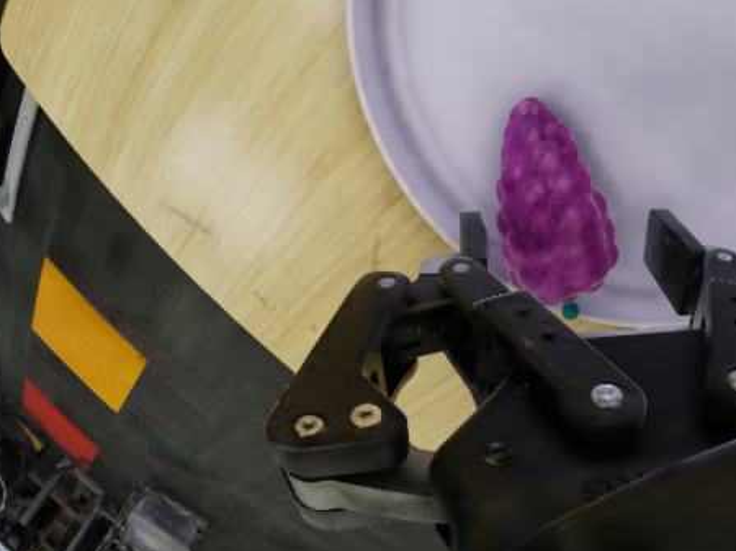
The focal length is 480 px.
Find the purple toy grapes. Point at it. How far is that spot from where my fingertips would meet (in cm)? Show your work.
Where the fingertips would meet: at (563, 228), depth ≈ 16.8 cm
Purple toy grapes: at (558, 208), depth ≈ 15.7 cm
Ahead = object depth − fingertip depth = 15.7 − 16.8 = -1.1 cm
Right of the fingertips ≈ -0.5 cm
Down from the fingertips ≈ -0.7 cm
Straight-line distance = √(ahead² + right² + down²) = √((-1.1)² + (-0.5)² + (-0.7)²) = 1.4 cm
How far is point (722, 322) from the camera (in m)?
0.084
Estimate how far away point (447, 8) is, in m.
0.171
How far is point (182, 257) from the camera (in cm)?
25.1
